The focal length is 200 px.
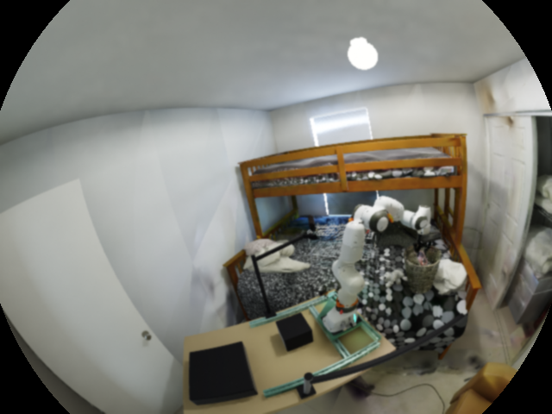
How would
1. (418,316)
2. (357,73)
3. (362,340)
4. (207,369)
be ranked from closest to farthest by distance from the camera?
(207,369) < (362,340) < (418,316) < (357,73)

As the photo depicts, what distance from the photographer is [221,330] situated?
119.7 cm

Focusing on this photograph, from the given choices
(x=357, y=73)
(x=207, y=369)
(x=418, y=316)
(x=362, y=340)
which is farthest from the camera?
(x=357, y=73)

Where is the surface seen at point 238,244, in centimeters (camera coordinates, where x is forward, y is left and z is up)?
(216.1, 41.2, -41.2)

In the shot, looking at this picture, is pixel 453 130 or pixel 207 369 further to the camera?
pixel 453 130

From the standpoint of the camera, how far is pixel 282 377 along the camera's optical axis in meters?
0.798

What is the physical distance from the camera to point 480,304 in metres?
1.227

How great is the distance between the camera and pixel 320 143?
8.511ft

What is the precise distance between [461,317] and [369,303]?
83.2 centimetres

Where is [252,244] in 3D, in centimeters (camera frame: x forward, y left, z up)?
(202.2, 24.2, -38.3)

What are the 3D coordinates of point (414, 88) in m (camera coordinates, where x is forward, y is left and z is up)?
(1.730, -1.673, 1.433)

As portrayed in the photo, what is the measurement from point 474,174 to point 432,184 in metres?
1.421

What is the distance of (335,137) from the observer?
2.467 m

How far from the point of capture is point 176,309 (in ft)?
4.659

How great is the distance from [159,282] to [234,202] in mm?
1127

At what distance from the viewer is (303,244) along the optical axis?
7.353 ft

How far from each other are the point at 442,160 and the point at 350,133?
139.7cm

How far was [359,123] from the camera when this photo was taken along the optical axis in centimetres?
224.7

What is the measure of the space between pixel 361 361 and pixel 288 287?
91.6 centimetres

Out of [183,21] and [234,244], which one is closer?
[183,21]

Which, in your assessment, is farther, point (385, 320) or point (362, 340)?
point (385, 320)

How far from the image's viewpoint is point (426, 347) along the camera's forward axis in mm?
1016

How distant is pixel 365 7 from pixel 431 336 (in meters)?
1.312
